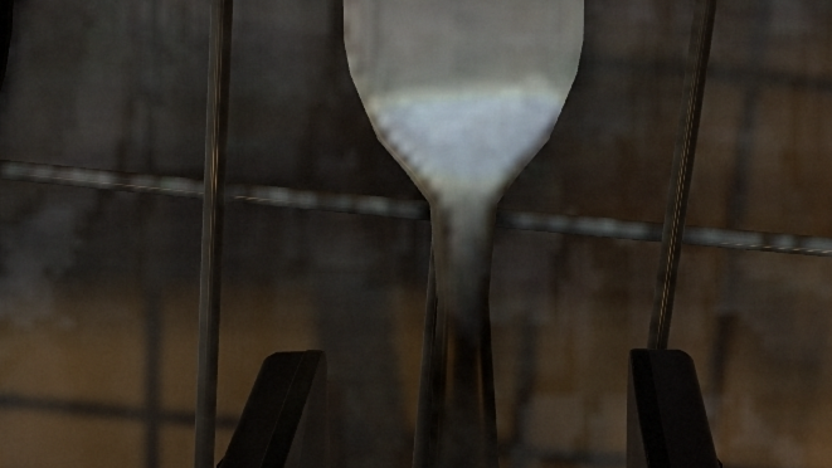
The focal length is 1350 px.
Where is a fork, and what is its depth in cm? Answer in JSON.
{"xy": [441, 63], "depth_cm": 14.3}
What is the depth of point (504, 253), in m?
0.194
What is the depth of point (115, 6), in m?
0.186
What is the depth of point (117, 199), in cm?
19.3
